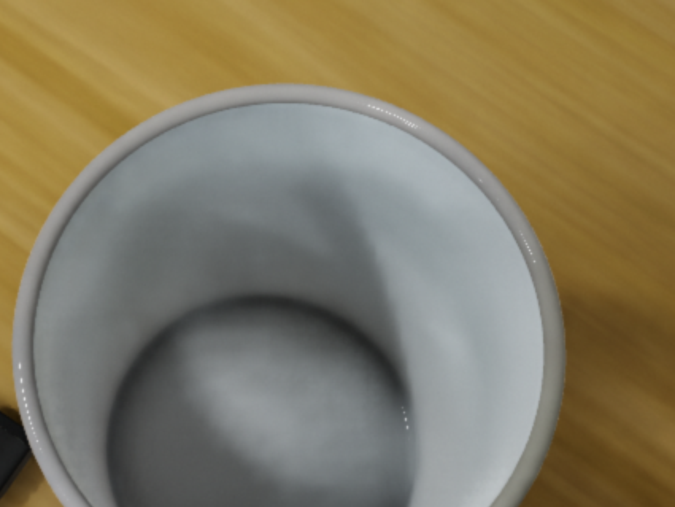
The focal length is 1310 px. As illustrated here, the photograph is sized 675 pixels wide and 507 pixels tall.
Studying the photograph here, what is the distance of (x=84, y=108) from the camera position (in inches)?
13.76

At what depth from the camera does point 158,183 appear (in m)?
0.241

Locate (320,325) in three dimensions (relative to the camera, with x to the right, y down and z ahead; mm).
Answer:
(-5, 18, 330)

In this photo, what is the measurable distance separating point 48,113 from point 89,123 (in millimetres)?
12

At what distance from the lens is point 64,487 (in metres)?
0.200

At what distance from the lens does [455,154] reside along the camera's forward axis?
22.3 cm

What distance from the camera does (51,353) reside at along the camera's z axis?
23.1cm

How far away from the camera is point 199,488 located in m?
0.315

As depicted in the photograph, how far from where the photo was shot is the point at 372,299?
30.6 centimetres

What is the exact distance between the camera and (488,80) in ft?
1.185

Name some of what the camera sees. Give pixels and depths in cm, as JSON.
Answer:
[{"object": "white cup", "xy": [304, 317], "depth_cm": 33.0}]

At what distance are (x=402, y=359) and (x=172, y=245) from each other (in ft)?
0.228

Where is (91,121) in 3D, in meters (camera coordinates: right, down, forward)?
(-0.066, -0.036, 0.348)
